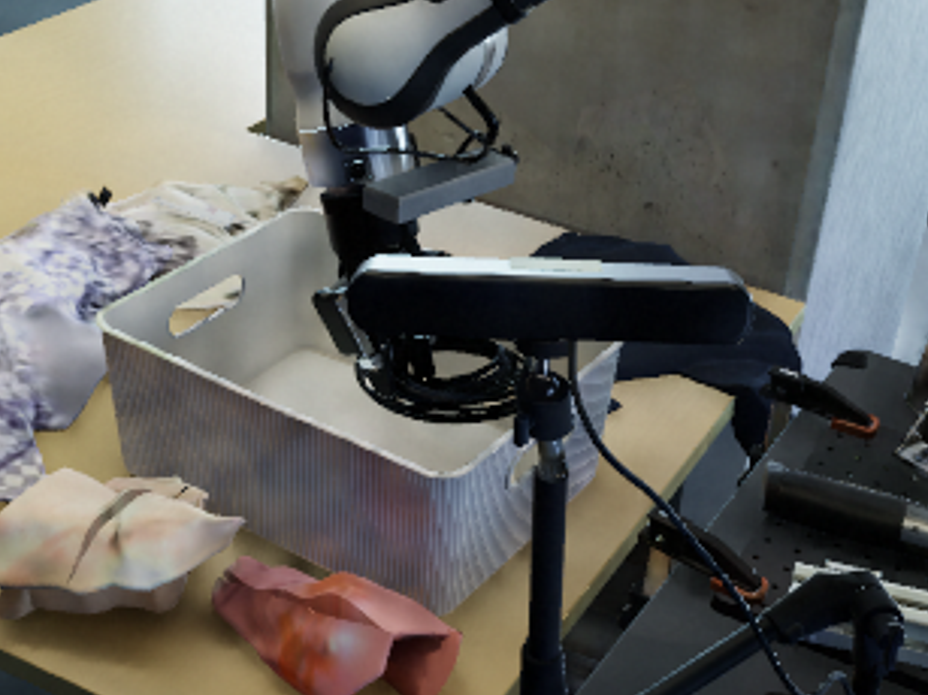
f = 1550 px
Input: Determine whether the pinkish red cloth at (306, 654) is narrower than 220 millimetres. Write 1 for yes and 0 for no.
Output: 1
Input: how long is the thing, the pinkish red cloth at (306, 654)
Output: approx. 203 millimetres
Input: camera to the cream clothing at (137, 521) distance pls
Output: approx. 1180 millimetres
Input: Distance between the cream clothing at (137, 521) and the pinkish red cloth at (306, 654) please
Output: approx. 164 millimetres
